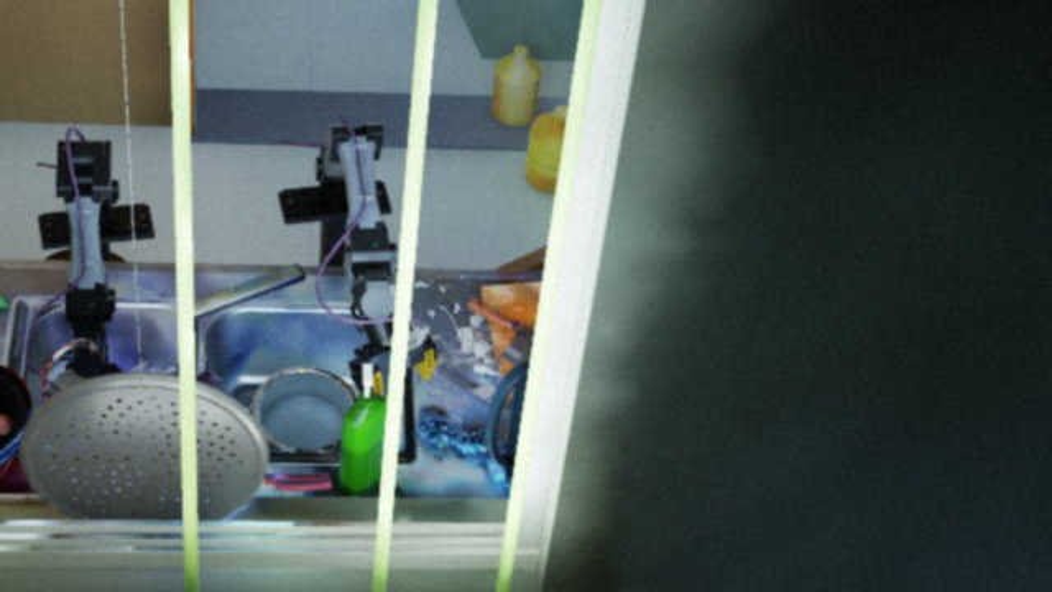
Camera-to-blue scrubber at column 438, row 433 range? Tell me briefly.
Maybe 3.80m.

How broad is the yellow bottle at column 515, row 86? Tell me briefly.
It measures about 0.12m.

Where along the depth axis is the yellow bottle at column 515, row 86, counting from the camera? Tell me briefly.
About 5.50m.

